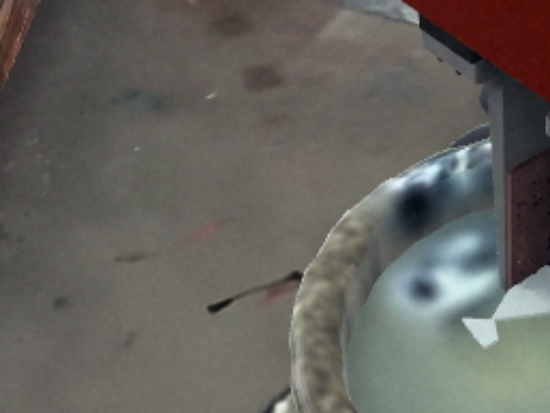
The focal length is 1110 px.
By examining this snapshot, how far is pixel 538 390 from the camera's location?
358mm

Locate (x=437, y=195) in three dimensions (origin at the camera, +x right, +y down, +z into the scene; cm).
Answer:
(5.9, -0.4, 40.2)

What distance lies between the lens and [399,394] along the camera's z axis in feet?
1.198

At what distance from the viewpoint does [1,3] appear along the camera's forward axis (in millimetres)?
737

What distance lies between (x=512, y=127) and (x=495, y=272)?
89 millimetres

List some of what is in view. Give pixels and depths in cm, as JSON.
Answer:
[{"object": "white paper scrap", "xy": [542, 302], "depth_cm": 35.8}]

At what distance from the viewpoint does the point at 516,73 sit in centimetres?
27.6

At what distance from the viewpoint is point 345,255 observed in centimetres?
38.1

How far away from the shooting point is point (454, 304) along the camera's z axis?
1.271 ft

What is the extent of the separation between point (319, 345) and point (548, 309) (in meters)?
0.074

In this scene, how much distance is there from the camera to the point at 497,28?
0.898ft

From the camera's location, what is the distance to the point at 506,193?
336mm

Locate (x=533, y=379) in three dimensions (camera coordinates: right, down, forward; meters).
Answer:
(0.084, 0.056, 0.361)

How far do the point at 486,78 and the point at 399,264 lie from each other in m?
0.118
